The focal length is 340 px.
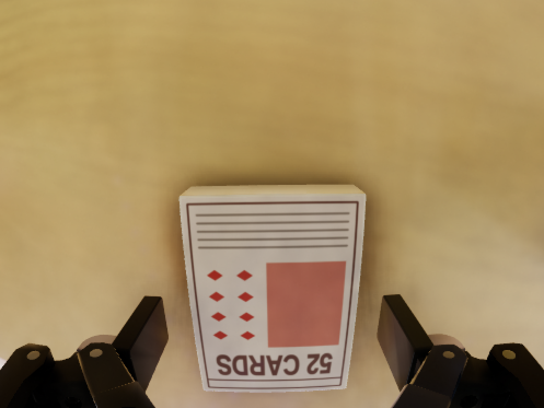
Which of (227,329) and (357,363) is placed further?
(357,363)

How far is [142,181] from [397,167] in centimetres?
10.4

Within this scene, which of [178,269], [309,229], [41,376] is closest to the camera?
[41,376]

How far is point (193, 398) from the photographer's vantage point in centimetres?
15.8

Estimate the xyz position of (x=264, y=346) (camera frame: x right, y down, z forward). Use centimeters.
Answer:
(-0.3, 5.7, 12.8)

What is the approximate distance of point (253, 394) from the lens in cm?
15.7

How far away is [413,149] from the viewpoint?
12.8cm

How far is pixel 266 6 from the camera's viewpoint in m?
0.115

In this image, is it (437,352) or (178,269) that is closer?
(437,352)

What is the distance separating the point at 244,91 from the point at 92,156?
0.070m

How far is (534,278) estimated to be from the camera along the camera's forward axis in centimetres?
14.4

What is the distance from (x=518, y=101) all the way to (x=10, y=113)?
238mm

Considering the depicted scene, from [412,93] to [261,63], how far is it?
6.1 centimetres

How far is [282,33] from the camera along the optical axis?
118 mm

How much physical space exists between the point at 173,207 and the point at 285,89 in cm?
6.5

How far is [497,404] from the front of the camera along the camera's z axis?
0.071 m

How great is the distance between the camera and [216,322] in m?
0.125

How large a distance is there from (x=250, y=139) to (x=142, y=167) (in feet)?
0.148

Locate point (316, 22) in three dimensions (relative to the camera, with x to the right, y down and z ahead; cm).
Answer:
(1.7, -7.0, 11.7)

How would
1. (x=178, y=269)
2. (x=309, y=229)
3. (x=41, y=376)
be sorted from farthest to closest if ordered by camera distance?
(x=178, y=269)
(x=309, y=229)
(x=41, y=376)

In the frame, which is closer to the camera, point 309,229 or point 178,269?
point 309,229

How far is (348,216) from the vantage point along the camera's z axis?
0.116m

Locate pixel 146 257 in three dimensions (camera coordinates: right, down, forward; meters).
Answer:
(-0.055, 0.023, 0.139)
